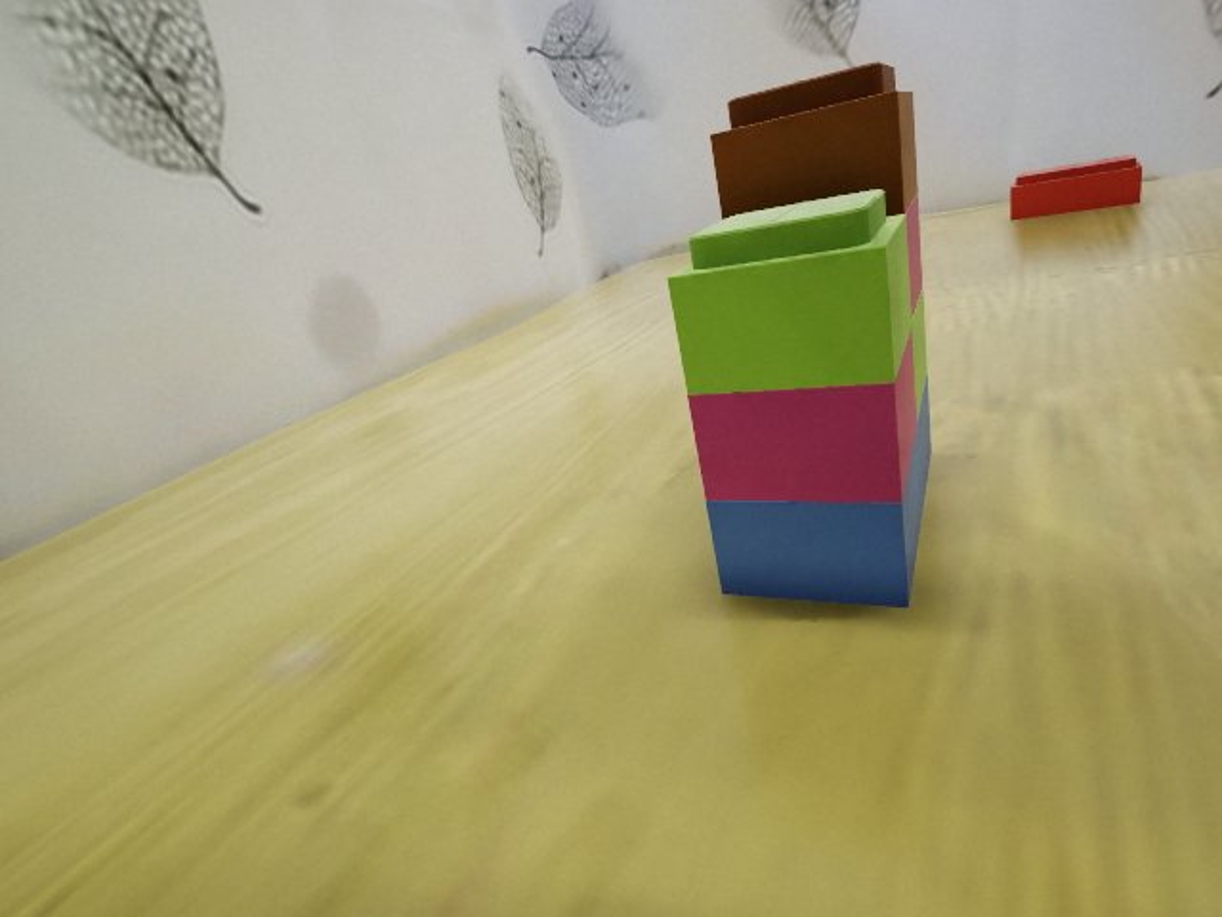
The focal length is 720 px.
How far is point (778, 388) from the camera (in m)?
0.110
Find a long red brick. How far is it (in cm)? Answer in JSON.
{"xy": [1104, 193], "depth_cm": 40.9}
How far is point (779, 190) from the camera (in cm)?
12.8
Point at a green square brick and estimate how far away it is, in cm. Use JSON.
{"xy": [833, 287], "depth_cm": 10.0}
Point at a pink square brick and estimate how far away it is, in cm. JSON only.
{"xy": [850, 447], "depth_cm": 10.9}
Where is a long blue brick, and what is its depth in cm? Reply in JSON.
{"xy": [877, 545], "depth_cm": 11.4}
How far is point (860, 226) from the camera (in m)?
0.099
